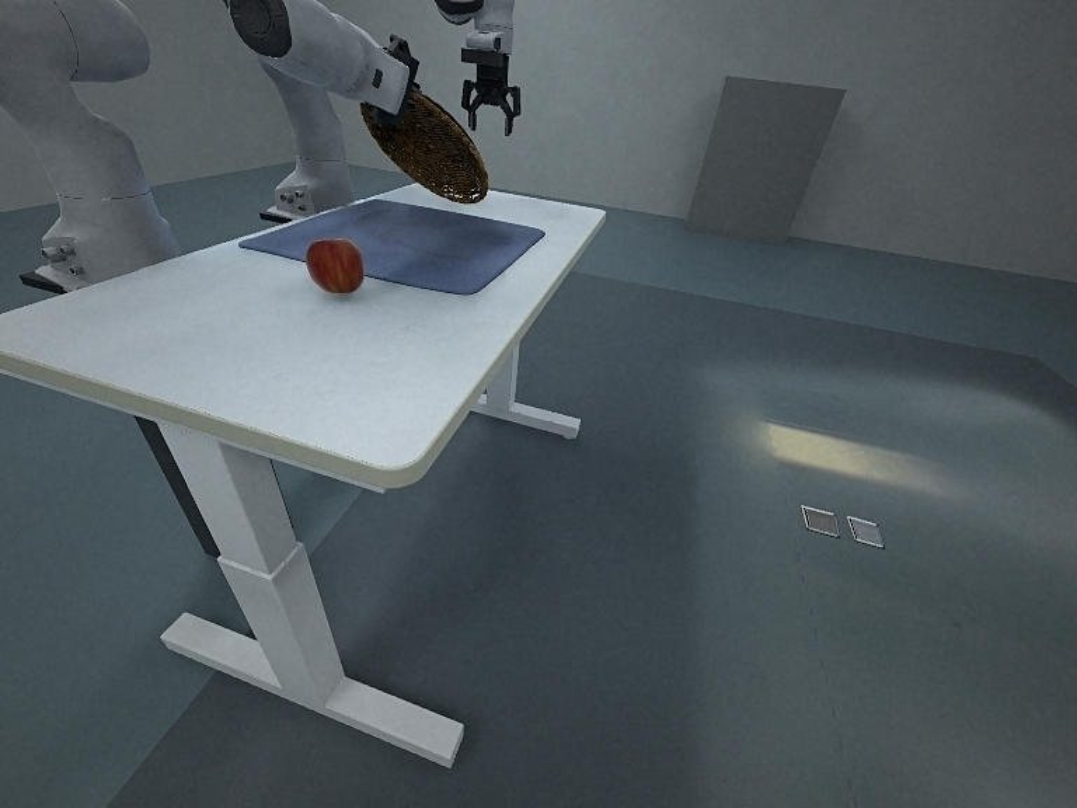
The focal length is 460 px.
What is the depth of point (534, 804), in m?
0.815
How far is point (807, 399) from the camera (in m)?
2.046
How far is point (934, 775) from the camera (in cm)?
91.2
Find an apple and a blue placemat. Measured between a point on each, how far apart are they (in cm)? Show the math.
Apple: at (328, 274), depth ~ 60.2 cm
Blue placemat: at (391, 236), depth ~ 87.2 cm
Offset across the image ~ 14.9 cm
Depth offset = 87.2 - 60.2 = 27.0 cm
Distance = sqrt(offset across the image**2 + depth offset**2) = sqrt(14.9**2 + 27.0**2) = 30.8 cm
